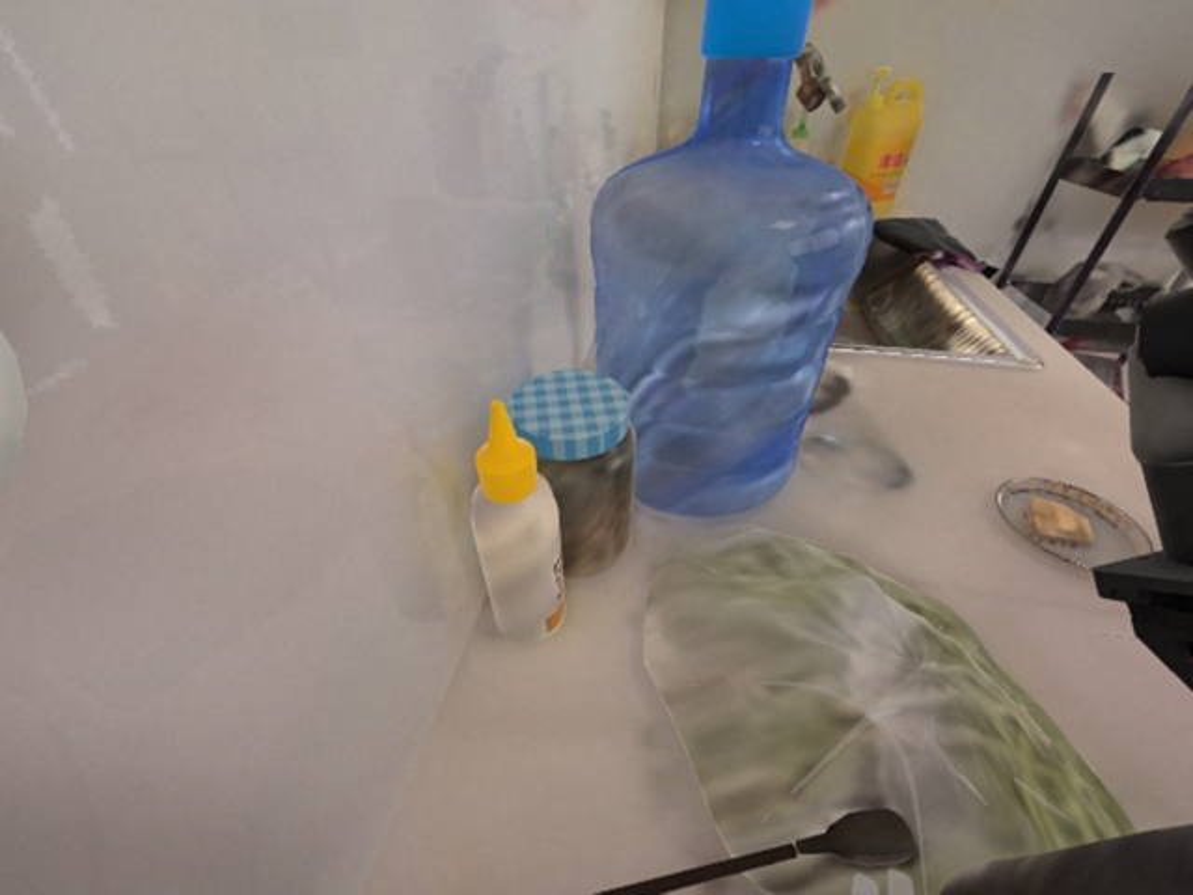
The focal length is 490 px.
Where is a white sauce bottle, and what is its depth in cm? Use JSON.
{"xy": [535, 588], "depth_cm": 28.5}
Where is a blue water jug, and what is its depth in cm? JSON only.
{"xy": [757, 288], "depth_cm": 27.0}
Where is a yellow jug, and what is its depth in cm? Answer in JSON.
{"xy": [886, 150], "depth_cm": 101.8}
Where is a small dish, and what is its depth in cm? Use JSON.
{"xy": [1121, 528], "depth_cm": 39.2}
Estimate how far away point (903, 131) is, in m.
1.004
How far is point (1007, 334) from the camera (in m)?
0.654
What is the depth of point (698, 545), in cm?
36.4
